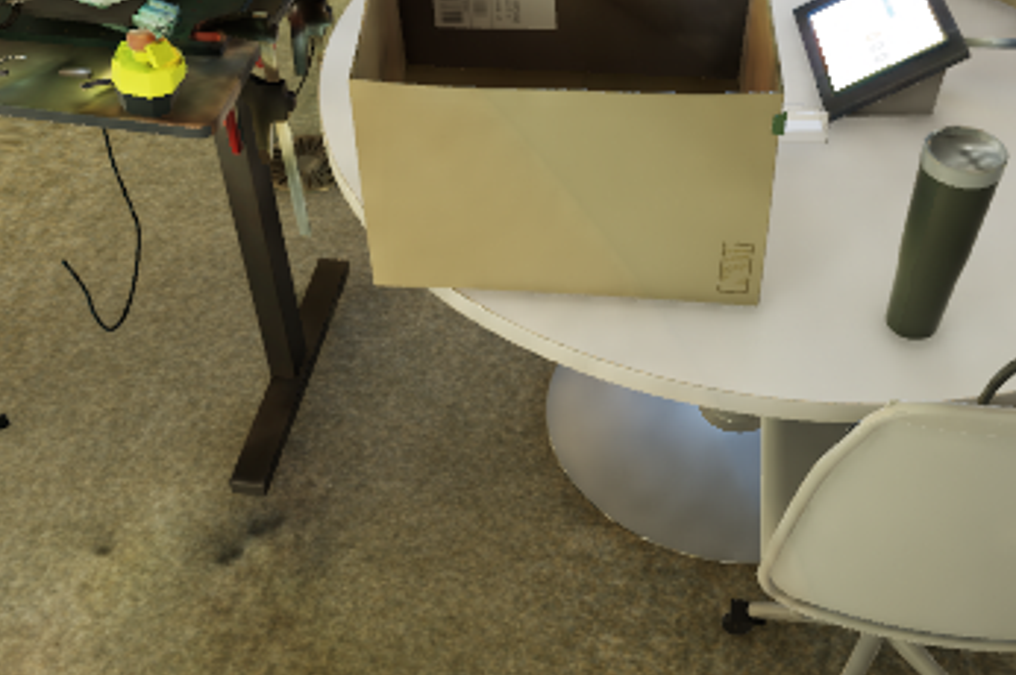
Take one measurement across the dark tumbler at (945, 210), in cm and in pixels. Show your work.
True span ≈ 24.0 cm
Edge pixels: (903, 337), (974, 126)
Apparent span = sqrt((974 - 903)^2 + (337 - 126)^2) = 223 px
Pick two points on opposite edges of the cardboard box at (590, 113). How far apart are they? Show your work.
True span ≈ 44.8 cm
Edge pixels: (349, 101), (786, 124)
Apparent span = sqrt((786 - 349)^2 + (124 - 101)^2) = 438 px
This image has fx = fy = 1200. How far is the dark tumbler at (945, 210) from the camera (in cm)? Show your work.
Depth = focal length * true span / apparent span = 1200 * 24.0 / 223 = 129.1 cm
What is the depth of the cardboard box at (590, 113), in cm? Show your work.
Depth = focal length * true span / apparent span = 1200 * 44.8 / 438 = 122.7 cm
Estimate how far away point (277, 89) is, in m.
1.684
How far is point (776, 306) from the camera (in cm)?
140.4
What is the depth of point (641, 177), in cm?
128.4
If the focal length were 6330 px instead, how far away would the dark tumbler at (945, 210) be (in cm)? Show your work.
Depth = focal length * true span / apparent span = 6330 * 24.0 / 223 = 681.3 cm
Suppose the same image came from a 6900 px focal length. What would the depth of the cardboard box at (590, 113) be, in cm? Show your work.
Depth = focal length * true span / apparent span = 6900 * 44.8 / 438 = 705.8 cm
